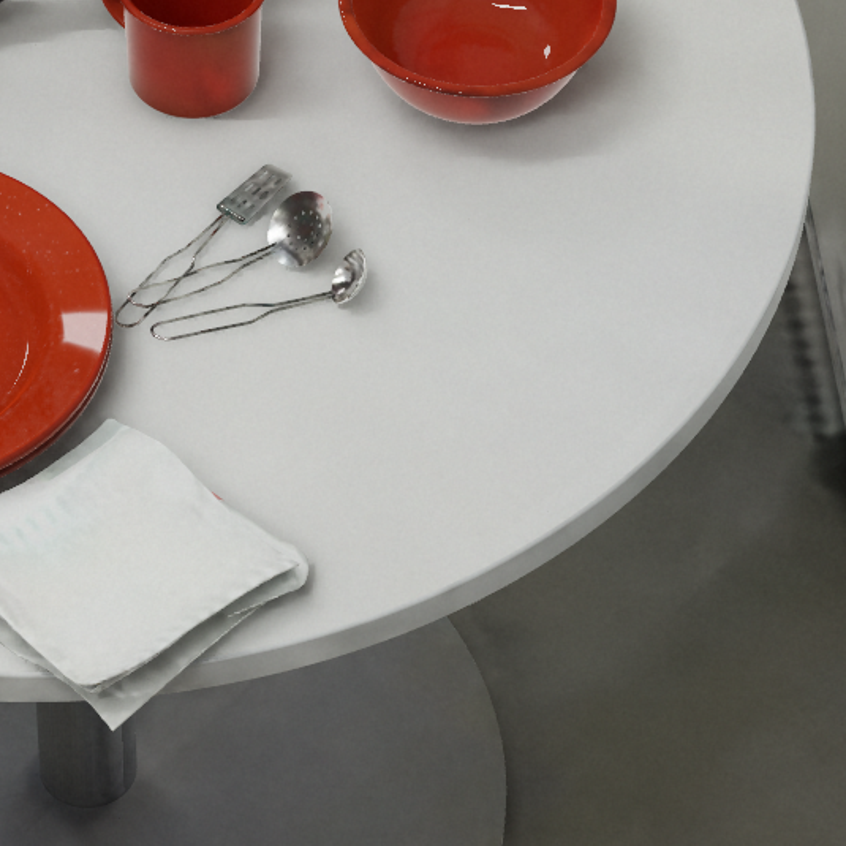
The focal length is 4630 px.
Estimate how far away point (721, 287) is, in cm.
269.3
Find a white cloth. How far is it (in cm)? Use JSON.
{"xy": [132, 582], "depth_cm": 251.1}
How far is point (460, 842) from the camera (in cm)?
329.3
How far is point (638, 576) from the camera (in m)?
3.48
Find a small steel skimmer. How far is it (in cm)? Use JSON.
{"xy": [285, 253], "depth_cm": 270.0}
